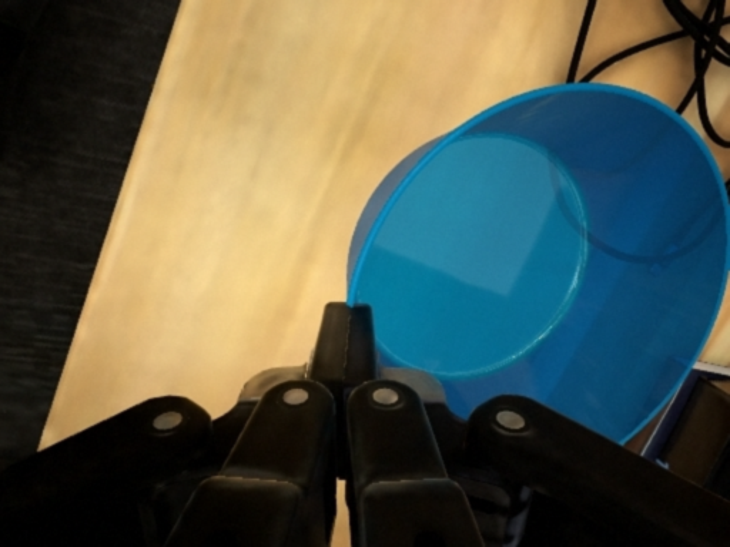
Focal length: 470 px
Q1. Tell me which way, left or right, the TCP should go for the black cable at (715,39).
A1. right

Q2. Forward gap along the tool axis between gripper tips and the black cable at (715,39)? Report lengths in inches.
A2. 6.2

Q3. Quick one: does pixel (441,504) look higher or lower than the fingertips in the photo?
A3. lower

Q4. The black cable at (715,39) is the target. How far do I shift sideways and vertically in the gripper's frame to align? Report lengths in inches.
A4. right: 7.1 / up: 3.3

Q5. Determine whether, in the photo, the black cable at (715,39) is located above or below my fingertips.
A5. above

